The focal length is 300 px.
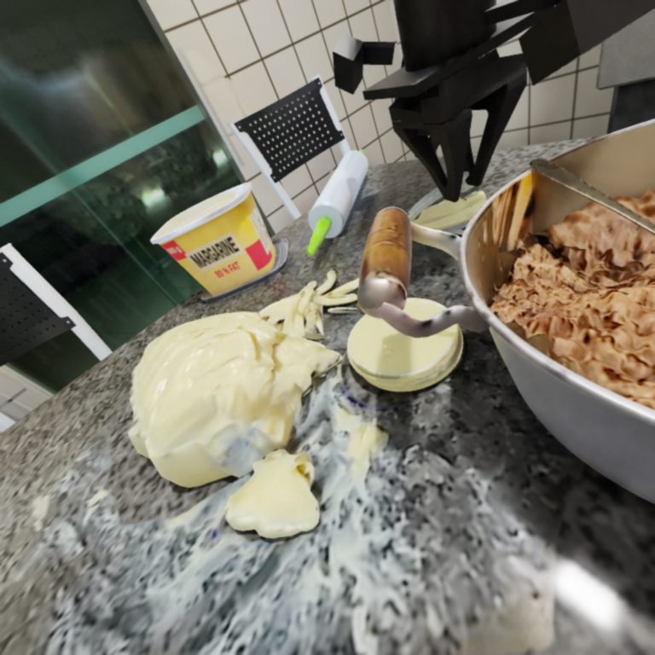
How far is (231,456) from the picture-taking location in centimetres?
18.1

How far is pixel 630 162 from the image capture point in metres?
0.161

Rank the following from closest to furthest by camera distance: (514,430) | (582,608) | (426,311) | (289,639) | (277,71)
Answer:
1. (582,608)
2. (289,639)
3. (514,430)
4. (426,311)
5. (277,71)

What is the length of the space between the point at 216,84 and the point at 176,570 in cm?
181.9

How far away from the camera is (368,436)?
17.9cm

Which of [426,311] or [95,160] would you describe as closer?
[426,311]

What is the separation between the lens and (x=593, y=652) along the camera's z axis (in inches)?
3.78

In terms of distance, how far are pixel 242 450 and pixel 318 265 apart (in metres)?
0.237

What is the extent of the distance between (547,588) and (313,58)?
2.188 meters

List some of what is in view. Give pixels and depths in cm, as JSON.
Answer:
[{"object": "rolling pin", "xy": [352, 165], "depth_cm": 46.5}, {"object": "metal pot", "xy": [588, 431], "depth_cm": 9.8}, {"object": "small yellow dough scrap", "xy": [282, 512], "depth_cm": 15.3}, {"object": "chair", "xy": [63, 323], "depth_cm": 66.8}, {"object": "yellow margarine tub", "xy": [235, 232], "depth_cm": 36.0}]

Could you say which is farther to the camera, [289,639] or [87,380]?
[87,380]

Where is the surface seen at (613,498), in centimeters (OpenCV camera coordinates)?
(11.3, 6.8, 11.9)

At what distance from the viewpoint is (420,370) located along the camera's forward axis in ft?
0.582

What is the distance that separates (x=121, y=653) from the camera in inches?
5.86

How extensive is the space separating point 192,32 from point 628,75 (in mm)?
1582

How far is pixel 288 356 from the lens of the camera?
0.744ft

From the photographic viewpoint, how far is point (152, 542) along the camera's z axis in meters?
0.186

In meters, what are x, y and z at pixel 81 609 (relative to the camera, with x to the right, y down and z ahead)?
(-0.142, 0.162, 0.173)
